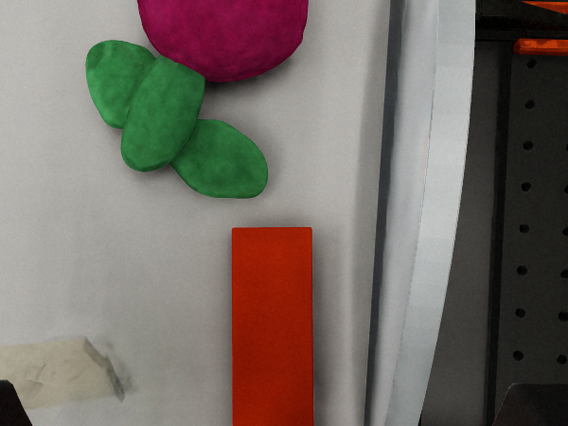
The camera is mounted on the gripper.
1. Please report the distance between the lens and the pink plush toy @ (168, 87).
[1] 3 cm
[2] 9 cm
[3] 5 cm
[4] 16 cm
[4]
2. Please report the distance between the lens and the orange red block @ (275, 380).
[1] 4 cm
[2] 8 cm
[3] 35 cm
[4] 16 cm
[4]
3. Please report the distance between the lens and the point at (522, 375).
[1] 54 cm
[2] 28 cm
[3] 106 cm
[2]
